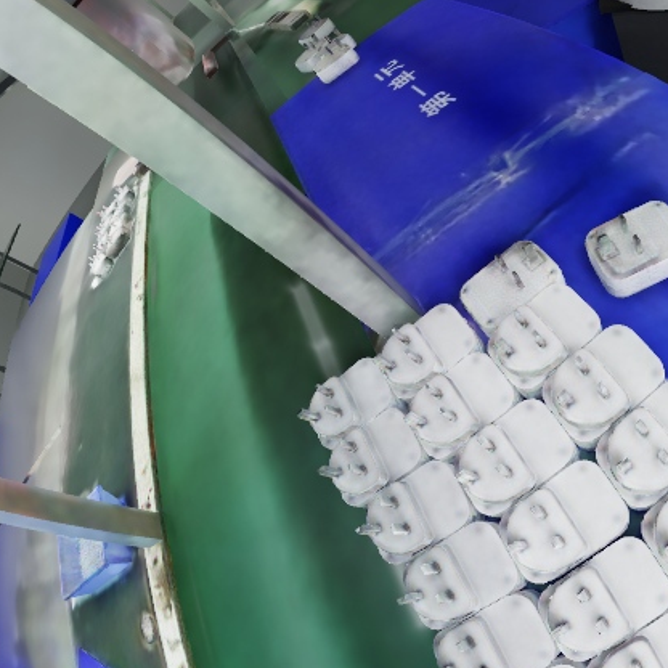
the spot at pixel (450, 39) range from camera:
0.597 m
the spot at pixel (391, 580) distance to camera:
0.343 m
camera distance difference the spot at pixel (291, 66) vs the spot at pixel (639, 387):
0.676 m
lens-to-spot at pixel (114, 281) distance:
1.021 m
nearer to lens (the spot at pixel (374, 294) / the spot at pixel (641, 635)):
the spot at pixel (641, 635)
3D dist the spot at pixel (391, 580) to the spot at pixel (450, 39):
0.722 m
